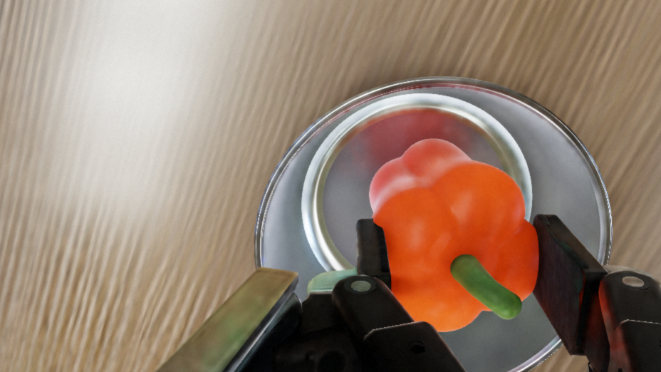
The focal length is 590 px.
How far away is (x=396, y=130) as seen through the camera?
0.753ft

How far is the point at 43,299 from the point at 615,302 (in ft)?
0.767

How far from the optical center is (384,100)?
222 mm

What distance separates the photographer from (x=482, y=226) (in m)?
0.152

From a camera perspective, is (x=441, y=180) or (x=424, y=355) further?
(x=441, y=180)

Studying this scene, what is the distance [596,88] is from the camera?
8.80 inches

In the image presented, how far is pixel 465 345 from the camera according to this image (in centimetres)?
23.1

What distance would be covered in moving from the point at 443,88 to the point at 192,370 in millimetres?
151

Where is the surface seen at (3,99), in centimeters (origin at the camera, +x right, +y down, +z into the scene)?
(-12.6, -3.3, 23.0)

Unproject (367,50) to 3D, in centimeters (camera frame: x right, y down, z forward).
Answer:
(1.4, -5.1, 22.1)

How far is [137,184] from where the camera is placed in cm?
24.0

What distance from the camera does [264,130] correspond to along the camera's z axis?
0.761ft

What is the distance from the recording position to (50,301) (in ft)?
0.851

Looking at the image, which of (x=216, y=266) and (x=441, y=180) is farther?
(x=216, y=266)

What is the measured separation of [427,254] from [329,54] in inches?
3.94

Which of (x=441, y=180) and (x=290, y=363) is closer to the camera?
(x=290, y=363)

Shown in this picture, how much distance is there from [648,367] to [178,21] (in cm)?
18.9
